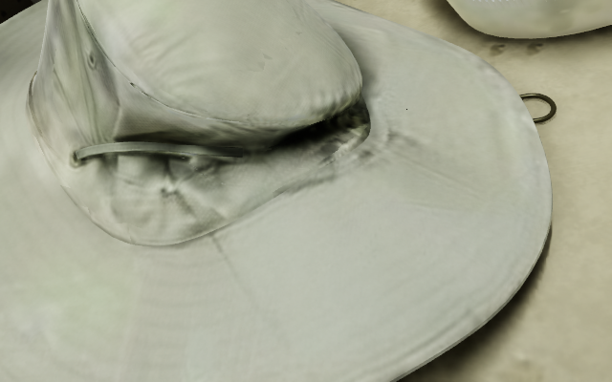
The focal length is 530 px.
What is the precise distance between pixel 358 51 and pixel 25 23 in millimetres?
244

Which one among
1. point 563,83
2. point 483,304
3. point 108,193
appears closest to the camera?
point 483,304

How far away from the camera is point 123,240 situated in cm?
25.8

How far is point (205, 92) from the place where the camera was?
214mm

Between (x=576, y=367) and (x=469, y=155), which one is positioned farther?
(x=469, y=155)

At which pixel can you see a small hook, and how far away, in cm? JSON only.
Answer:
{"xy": [546, 118], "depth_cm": 29.5}

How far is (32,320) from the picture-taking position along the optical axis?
0.775 ft

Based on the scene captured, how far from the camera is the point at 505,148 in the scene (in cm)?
27.2

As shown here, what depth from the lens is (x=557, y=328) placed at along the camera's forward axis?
0.223m

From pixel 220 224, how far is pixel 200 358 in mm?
65

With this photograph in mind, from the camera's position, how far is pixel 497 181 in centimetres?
25.4

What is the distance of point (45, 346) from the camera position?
0.226 metres

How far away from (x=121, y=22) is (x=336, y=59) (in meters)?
0.101

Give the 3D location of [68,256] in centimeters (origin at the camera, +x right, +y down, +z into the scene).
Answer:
(-11.6, 3.2, 25.6)

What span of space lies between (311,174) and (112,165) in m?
0.101

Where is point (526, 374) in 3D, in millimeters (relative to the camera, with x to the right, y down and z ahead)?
(90, 75, 215)

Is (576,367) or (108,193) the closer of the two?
(576,367)

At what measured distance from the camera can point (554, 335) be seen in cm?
22.2
